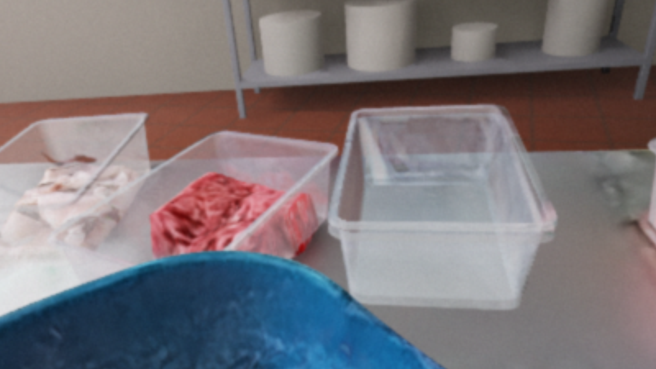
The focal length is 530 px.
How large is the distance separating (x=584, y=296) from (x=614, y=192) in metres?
0.147

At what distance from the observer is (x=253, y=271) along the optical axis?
0.845 ft

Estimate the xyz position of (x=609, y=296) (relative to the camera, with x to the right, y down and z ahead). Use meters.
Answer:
(0.172, 0.071, 0.341)

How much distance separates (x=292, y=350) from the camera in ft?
0.819

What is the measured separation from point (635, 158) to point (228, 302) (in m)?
0.415

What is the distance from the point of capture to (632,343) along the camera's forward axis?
1.001 ft

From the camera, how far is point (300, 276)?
0.246 meters

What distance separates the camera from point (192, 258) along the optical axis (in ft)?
0.854

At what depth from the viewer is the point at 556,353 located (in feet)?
0.986

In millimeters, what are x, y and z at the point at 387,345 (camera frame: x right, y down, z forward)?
(22, 63, 204)

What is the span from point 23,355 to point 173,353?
68 mm

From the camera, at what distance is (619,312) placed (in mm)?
328

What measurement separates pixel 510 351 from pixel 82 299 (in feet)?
0.758

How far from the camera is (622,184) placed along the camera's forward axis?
465 mm

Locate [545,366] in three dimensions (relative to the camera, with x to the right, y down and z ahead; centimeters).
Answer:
(11.6, 10.0, 29.2)

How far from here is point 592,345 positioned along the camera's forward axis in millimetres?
305

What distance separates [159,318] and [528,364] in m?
0.199
